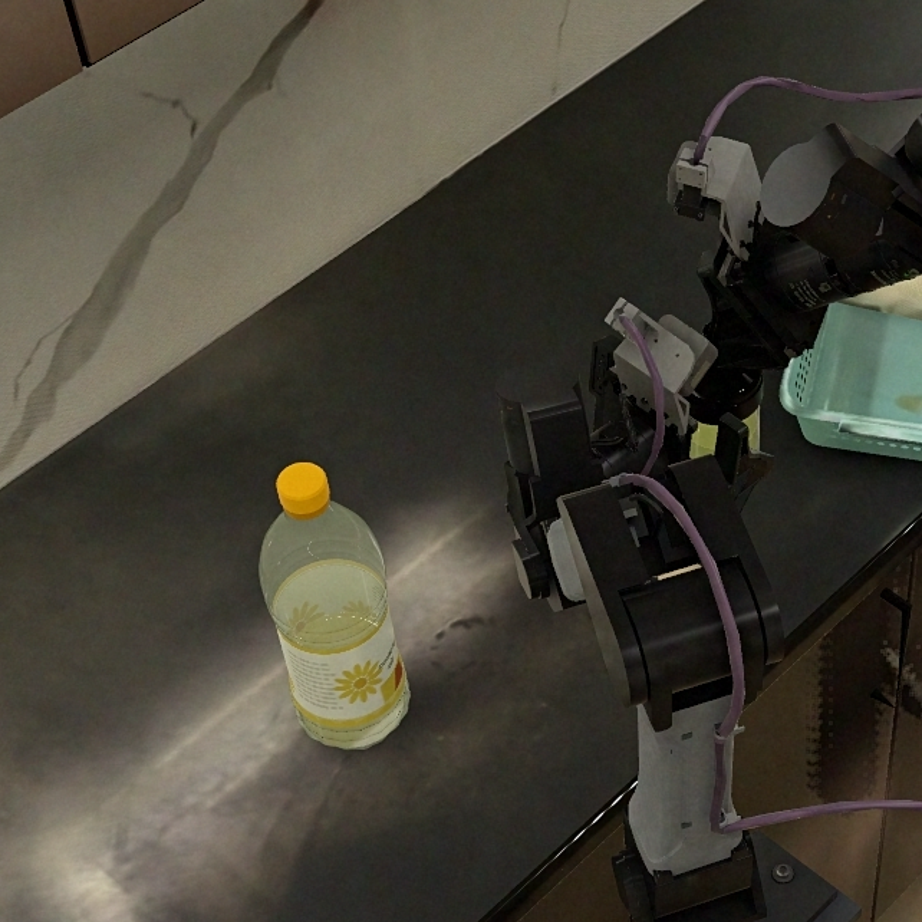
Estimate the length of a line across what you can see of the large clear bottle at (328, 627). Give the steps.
Real size ~ 7.9 cm
Edge pixels: (278, 637), (390, 615)
Apparent size = sqrt((390 - 278)**2 + (637 - 615)**2) = 114 px
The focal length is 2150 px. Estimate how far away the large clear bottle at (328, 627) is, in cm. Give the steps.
Depth = focal length * real size / apparent size = 2150 * 7.9 / 114 = 149.0 cm
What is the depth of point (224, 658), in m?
1.645
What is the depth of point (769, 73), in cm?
208.0
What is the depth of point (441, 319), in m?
1.872
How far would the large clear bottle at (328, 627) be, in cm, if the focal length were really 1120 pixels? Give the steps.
Depth = focal length * real size / apparent size = 1120 * 7.9 / 114 = 77.6 cm
